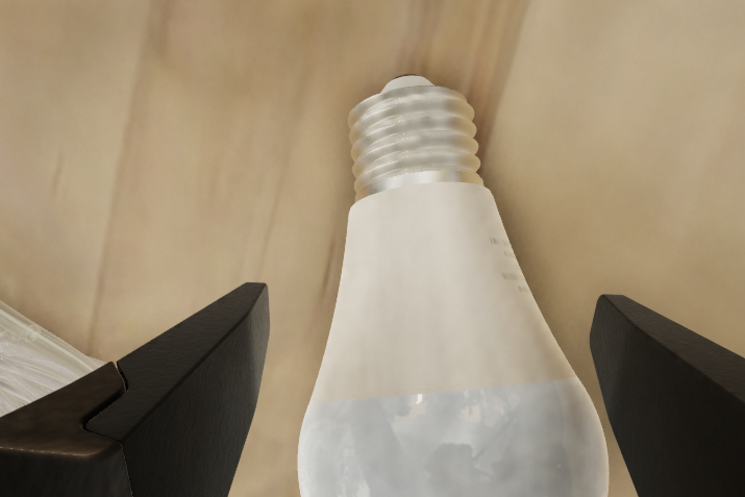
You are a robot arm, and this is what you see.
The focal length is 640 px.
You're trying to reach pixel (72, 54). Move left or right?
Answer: left
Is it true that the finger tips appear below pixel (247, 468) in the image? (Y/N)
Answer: N
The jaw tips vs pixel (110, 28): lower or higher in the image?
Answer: lower
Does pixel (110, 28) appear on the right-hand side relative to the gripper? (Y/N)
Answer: N
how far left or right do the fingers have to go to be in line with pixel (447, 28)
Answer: right by 0.2 inches
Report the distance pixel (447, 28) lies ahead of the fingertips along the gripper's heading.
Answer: 2.4 inches
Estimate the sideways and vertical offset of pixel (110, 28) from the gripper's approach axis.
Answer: left by 3.1 inches; up by 1.5 inches
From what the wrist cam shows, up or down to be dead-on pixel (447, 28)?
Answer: up
